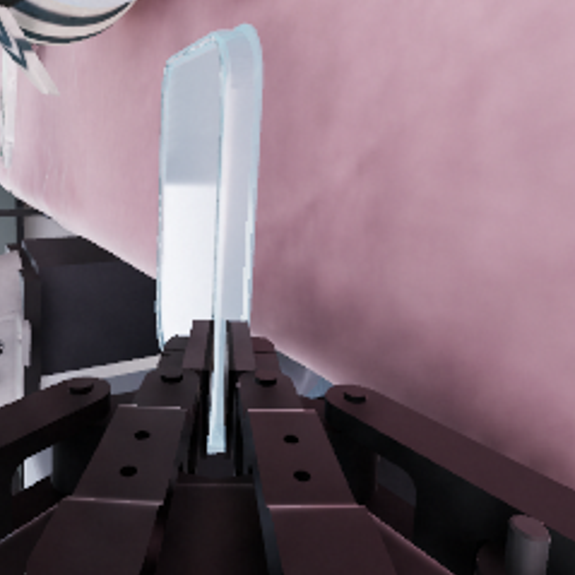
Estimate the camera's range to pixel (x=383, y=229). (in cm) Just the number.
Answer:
13.1
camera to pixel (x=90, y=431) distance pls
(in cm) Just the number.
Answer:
10.3
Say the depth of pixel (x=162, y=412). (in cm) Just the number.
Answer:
9.1
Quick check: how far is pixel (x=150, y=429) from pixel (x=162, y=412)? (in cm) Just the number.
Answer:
0.5
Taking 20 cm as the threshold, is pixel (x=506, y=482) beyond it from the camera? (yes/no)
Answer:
no
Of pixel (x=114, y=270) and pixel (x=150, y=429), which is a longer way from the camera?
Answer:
pixel (x=114, y=270)
